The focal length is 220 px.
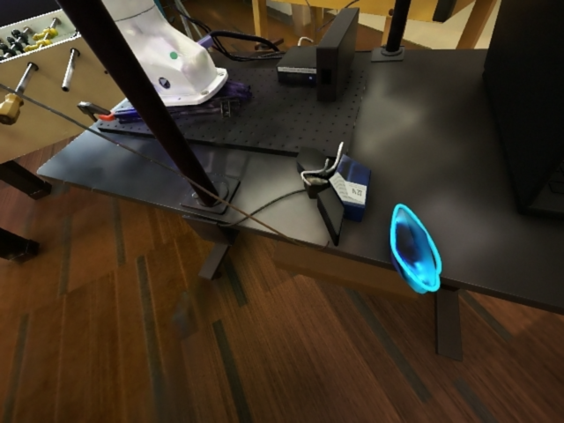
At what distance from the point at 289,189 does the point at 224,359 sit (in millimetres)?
884

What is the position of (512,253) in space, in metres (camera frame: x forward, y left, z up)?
(0.264, -0.272, -0.049)

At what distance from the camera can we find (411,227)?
26.3 cm

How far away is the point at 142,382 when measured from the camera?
916mm

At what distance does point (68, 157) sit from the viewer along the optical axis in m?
0.515

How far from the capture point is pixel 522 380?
2.477 feet

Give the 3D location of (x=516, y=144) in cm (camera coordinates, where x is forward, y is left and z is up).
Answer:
(29.7, -31.1, 8.8)

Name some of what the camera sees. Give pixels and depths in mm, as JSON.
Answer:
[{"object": "black rectangular box", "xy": [329, 73], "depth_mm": 423}, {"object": "adapter", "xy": [346, 181], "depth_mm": 307}]

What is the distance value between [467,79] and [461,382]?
0.948 metres

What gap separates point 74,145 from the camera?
0.539 m

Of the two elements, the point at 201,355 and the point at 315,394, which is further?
the point at 201,355

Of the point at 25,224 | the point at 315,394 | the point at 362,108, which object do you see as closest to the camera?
the point at 362,108

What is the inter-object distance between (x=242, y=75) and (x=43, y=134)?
977mm

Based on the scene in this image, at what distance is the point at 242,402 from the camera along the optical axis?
83.3 cm

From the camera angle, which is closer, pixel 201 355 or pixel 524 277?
pixel 524 277

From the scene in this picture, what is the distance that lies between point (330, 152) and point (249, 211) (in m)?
0.171

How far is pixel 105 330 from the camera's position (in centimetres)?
106.1

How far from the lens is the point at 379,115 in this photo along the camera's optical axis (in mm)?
444
